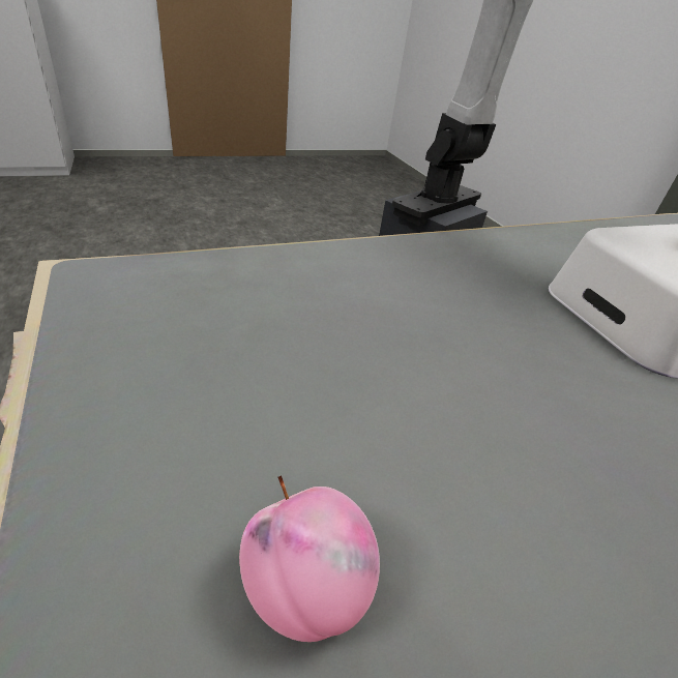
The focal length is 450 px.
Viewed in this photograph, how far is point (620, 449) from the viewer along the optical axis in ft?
1.334

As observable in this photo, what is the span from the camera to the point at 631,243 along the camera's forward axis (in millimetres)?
559

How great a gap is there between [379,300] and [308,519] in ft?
1.209

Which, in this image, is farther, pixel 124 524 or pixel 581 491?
pixel 581 491

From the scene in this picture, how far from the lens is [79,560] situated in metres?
0.271

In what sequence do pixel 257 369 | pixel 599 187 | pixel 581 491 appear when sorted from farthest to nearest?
pixel 599 187, pixel 257 369, pixel 581 491

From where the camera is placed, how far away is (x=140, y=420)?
0.365 meters

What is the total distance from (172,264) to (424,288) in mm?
335

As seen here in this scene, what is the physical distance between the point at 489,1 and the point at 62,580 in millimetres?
833

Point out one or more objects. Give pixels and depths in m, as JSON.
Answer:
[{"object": "pink peach", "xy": [288, 557], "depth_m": 0.219}, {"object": "white plastic bin", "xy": [652, 273], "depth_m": 0.500}]

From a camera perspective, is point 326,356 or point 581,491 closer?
point 581,491

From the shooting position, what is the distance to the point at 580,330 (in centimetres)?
56.0

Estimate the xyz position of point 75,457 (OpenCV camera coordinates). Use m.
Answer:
(-0.202, 0.090, 0.329)

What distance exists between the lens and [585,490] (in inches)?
14.40

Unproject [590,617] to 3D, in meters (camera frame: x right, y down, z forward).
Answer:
(0.158, 0.176, 0.286)

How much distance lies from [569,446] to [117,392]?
0.403 meters

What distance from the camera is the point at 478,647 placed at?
263 millimetres

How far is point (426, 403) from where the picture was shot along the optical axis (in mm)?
424
